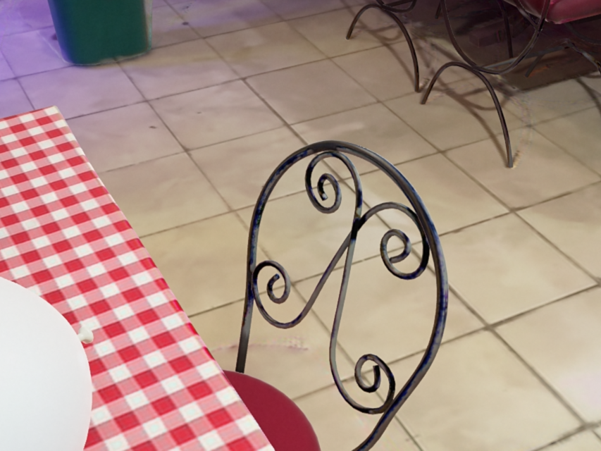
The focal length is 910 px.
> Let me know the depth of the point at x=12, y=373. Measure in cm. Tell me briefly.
56.3 cm, roughly.
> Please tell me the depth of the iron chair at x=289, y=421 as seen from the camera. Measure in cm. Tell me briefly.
It's about 110.4 cm away.
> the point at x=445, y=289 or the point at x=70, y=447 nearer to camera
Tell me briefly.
Closer: the point at x=70, y=447
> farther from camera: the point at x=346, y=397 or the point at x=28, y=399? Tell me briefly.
The point at x=346, y=397 is further.
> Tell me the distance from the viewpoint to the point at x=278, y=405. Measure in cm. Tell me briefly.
About 112.3 cm.
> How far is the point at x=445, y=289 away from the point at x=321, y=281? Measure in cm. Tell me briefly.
approx 17.6 cm
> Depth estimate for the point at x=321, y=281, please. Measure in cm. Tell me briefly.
Looks like 105.3 cm.
